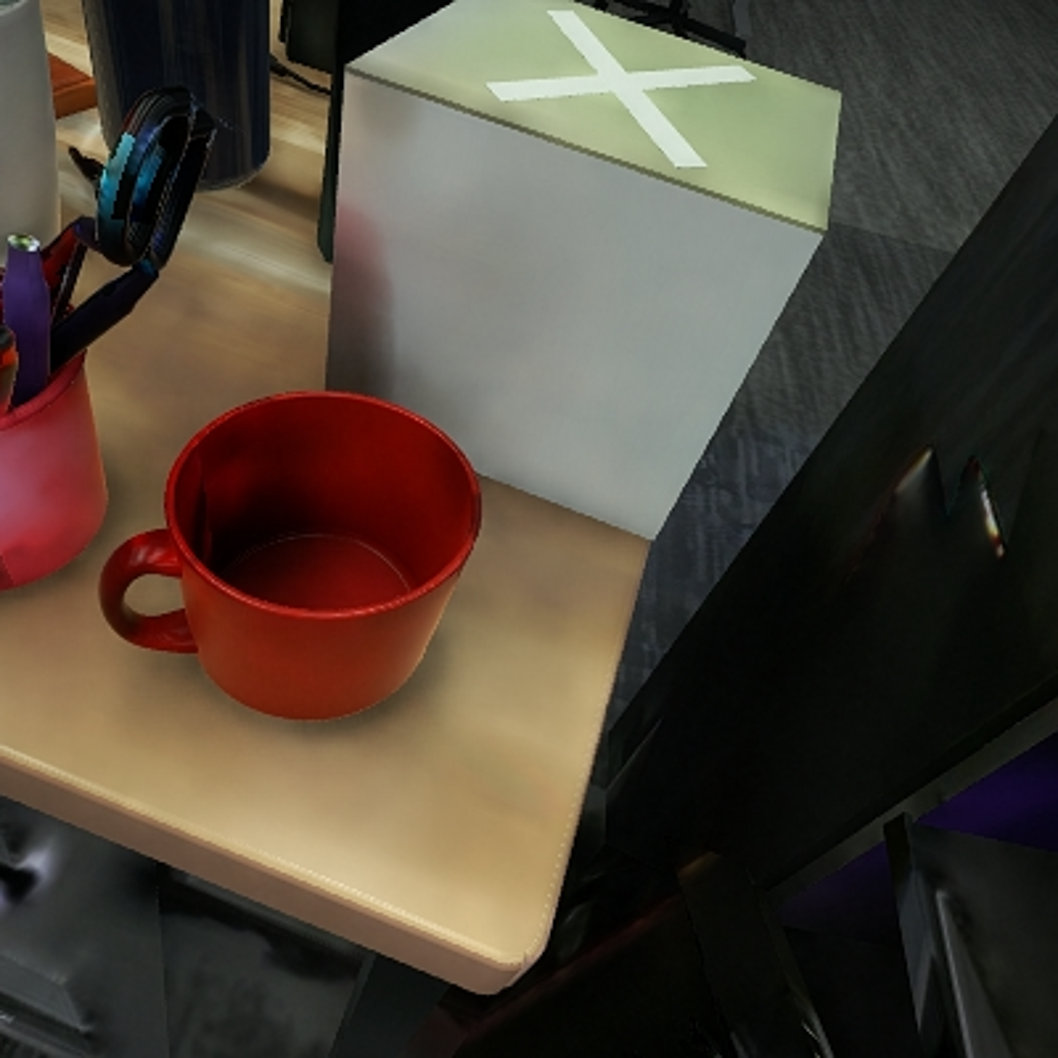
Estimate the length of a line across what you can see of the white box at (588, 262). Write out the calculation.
Real span ≈ 15.9 cm
Opposite edges: (339, 177), (772, 325)
Span in pixels = √((772 - 339)² + (325 - 177)²) = 458 px
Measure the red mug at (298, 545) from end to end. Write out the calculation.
Real span ≈ 11.0 cm
Opposite edges: (220, 689), (378, 399)
Span in pixels = √((378 - 220)² + (689 - 399)²) = 330 px
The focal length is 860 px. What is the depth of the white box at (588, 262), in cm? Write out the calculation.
Distance = focal length · real span / span in pixels = 860 · 15.9 / 458 = 29.9 cm
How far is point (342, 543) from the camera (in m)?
0.339
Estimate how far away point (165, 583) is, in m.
0.322
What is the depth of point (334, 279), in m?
0.336
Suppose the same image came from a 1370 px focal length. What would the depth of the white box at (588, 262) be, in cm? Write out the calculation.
Distance = focal length · real span / span in pixels = 1370 · 15.9 / 458 = 47.6 cm
